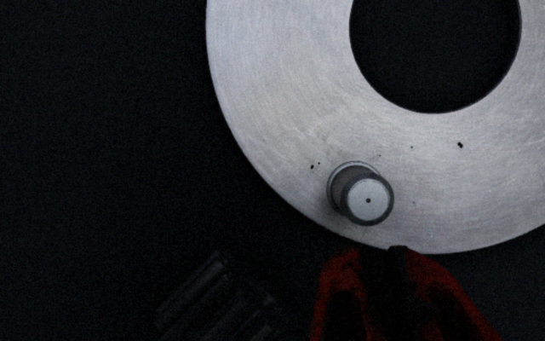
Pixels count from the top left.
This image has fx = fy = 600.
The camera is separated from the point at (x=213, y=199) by 19.1 cm.
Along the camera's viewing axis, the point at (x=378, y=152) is 18.1 cm out.
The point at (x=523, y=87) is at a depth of 18.0 cm.
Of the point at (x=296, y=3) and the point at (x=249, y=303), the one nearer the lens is the point at (x=249, y=303).
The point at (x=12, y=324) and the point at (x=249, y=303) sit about 9.0 cm from each other.
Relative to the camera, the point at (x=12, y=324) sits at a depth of 19.4 cm.
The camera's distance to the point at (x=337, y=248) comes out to 19.2 cm.
